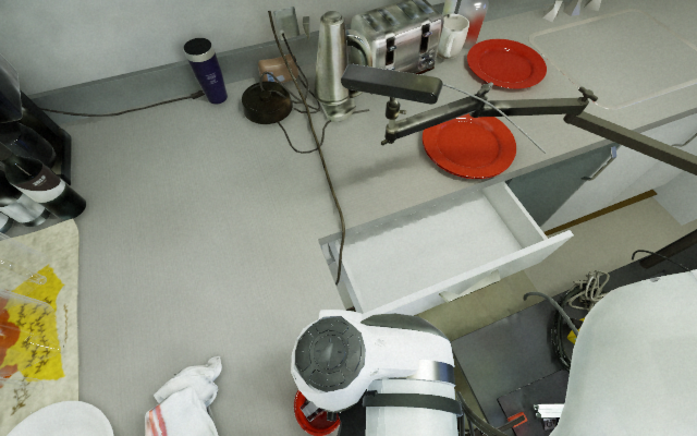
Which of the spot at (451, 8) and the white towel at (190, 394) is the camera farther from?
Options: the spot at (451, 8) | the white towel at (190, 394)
the spot at (451, 8)
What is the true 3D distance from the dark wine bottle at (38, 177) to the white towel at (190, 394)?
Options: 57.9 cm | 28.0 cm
57.9 cm
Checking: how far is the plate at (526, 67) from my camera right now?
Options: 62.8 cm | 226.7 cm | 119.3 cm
119.3 cm
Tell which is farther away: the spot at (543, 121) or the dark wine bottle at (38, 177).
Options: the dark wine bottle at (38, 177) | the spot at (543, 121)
the spot at (543, 121)
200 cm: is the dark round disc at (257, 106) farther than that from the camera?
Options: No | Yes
No
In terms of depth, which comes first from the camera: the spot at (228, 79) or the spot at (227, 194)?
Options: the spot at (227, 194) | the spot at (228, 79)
the spot at (227, 194)
